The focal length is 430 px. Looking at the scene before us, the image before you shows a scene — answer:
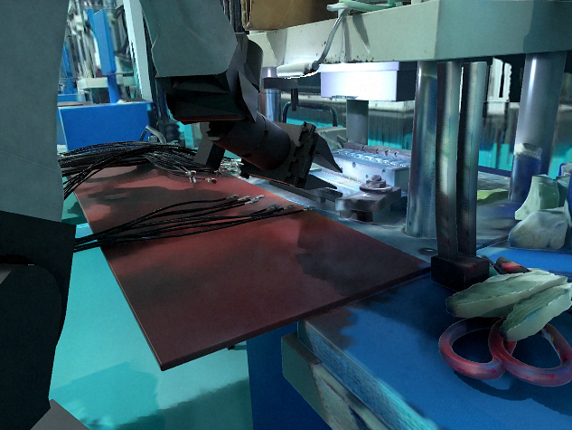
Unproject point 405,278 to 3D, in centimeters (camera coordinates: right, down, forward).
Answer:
(10.9, 5.8, 39.7)

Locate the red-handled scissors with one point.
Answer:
[448, 337]

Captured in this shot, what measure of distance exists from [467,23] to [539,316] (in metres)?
0.272

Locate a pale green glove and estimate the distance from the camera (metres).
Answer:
[532, 311], 0.267 metres

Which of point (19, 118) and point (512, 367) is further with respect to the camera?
point (512, 367)

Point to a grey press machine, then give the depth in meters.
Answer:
(415, 33), 0.407 meters

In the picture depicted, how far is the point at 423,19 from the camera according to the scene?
1.300 ft

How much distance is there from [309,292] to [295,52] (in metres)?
0.356

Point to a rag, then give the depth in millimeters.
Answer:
[533,231], 450 millimeters

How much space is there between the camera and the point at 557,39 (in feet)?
1.552

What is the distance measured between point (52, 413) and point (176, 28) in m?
0.283

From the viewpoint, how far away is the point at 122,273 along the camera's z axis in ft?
1.396

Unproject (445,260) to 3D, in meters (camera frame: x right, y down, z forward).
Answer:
(0.140, 0.040, 0.380)

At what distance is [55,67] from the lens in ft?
0.610

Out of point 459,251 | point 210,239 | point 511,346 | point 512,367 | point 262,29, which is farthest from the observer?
point 262,29

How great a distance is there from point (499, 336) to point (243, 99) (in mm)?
283

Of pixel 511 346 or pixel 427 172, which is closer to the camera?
pixel 511 346

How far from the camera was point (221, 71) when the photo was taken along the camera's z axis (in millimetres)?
372

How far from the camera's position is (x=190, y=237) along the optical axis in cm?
51.1

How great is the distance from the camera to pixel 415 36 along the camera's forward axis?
0.407m

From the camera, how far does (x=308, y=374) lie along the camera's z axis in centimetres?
33.5
